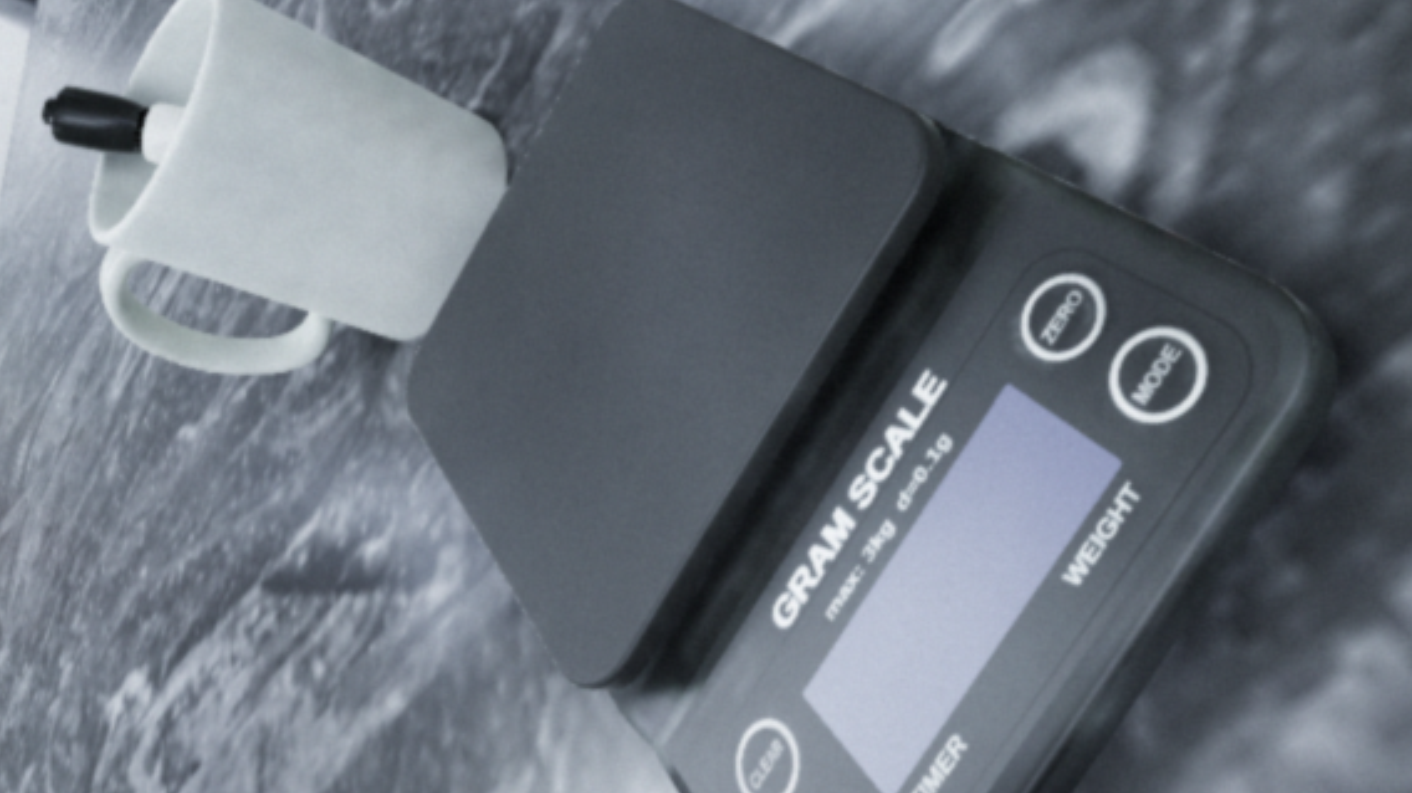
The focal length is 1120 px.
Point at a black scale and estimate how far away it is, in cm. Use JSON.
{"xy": [968, 448], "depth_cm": 18.3}
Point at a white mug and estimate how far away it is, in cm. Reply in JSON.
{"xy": [364, 200], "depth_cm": 31.8}
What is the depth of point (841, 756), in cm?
18.2
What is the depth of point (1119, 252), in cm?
17.5
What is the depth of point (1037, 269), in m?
0.185
